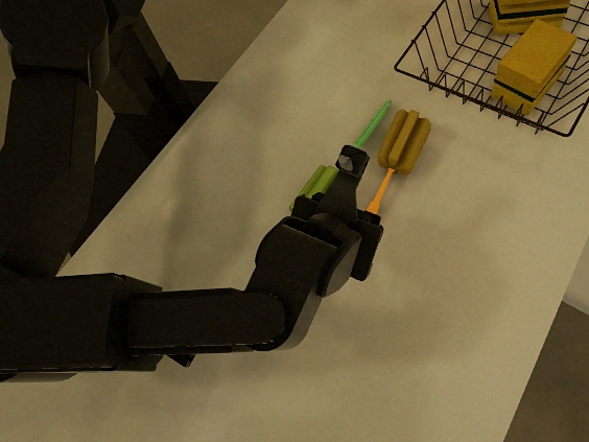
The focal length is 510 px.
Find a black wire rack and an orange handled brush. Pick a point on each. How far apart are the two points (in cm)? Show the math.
Black wire rack: at (475, 100), depth: about 69.3 cm
Orange handled brush: at (416, 131), depth: about 72.5 cm
Difference in the image plane: about 8.2 cm
Depth difference = 72.5 - 69.3 = 3.2 cm
Straight-line distance = sqrt(difference in the image plane^2 + depth difference^2) = sqrt(8.2^2 + 3.2^2) = 8.8 cm
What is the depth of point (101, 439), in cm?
63.5
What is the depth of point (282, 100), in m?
0.843
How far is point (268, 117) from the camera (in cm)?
83.1
